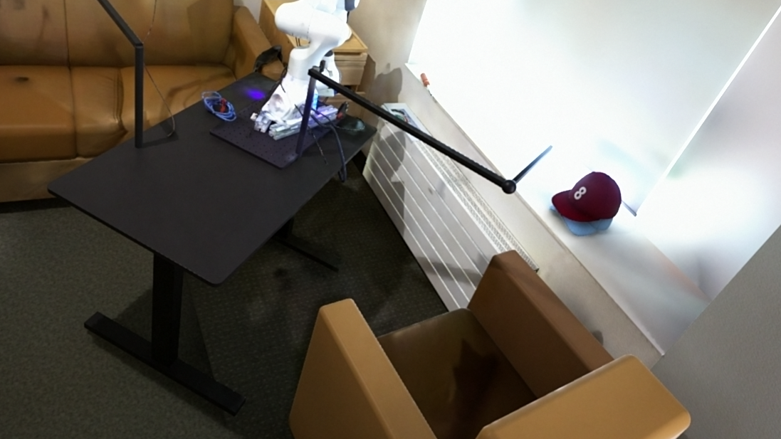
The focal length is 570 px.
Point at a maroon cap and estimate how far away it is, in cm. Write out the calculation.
Position in the image: (589, 204)
Opposite edges: (576, 181), (601, 219)
Size in pixels = √((601 − 576)² + (219 − 181)²) = 45 px
Real size ≈ 15.6 cm
Depth = focal length × real size / size in pixels = 570 × 15.6 / 45 = 197.6 cm
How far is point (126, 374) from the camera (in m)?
2.009
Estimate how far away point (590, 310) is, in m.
1.884
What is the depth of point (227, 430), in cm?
194.2
